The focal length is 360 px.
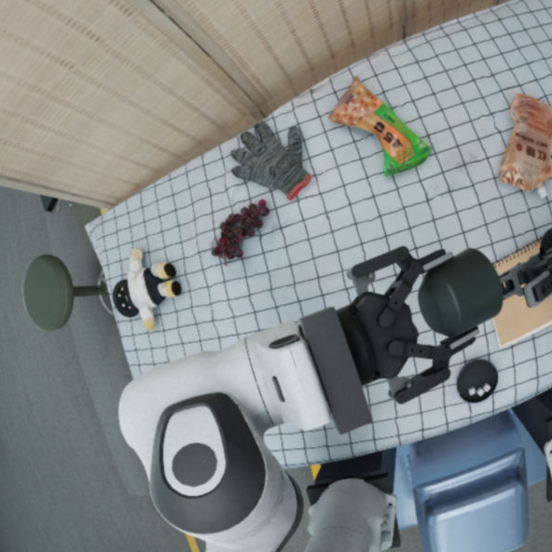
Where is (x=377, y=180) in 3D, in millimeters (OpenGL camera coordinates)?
(191, 170, -627)

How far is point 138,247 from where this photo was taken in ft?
2.622

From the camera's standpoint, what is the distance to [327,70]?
0.806 meters

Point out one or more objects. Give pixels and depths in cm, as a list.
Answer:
- dark cup (466, 280): 29.5 cm
- shallow round black container (480, 368): 57.0 cm
- grey knitted glove (282, 169): 66.9 cm
- green stool (48, 280): 110.0 cm
- brown spouted pouch (531, 131): 50.5 cm

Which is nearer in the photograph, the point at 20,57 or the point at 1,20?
the point at 1,20

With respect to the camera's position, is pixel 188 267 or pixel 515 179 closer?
pixel 515 179

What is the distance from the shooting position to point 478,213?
22.45 inches

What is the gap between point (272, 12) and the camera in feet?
1.768

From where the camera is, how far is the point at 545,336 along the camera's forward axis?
1.747 ft

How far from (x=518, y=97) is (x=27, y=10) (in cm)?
82.2

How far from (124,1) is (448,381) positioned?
823 mm

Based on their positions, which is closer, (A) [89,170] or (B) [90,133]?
(B) [90,133]

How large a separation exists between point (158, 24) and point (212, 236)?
433 millimetres

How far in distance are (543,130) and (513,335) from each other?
0.367m

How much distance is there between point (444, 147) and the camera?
583 millimetres

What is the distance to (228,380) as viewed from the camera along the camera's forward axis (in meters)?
0.280

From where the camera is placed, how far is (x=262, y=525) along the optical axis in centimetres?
22.3

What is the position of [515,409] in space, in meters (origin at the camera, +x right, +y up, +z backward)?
(0.680, -0.383, -0.806)
